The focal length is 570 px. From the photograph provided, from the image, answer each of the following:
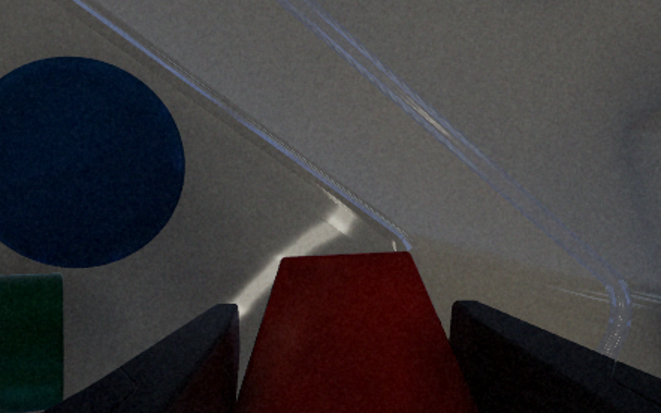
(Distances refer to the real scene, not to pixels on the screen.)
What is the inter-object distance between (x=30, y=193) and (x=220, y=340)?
0.035 m

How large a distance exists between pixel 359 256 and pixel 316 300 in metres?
0.011

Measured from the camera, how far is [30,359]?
107 mm

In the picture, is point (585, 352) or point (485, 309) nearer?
point (585, 352)

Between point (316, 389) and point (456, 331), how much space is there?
3.0cm

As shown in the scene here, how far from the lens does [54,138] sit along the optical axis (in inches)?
2.95

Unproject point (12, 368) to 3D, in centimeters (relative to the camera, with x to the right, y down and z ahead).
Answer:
(-6.1, 3.1, 10.6)

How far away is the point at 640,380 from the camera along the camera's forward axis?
0.072m

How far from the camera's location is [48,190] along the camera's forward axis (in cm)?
7.5

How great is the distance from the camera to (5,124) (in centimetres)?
7.2

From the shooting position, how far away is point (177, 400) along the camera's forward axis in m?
0.067

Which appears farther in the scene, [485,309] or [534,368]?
[485,309]

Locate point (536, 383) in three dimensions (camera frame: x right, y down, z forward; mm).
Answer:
(28, 24, 79)

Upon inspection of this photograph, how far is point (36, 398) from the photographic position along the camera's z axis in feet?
0.362

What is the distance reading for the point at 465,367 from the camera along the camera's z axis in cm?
10.3
